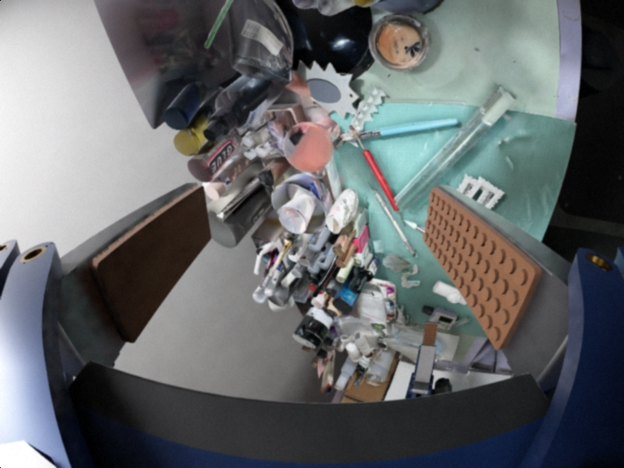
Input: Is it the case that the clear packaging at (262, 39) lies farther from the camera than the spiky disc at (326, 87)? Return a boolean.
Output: false
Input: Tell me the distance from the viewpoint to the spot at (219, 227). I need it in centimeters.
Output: roughly 35.2 centimeters
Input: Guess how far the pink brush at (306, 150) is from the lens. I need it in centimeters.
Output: roughly 24.1 centimeters
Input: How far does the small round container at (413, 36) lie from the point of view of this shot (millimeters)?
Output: roughly 167 millimeters
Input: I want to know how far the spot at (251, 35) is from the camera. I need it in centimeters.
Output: roughly 20.6 centimeters
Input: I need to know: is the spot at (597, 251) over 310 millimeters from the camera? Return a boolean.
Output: true
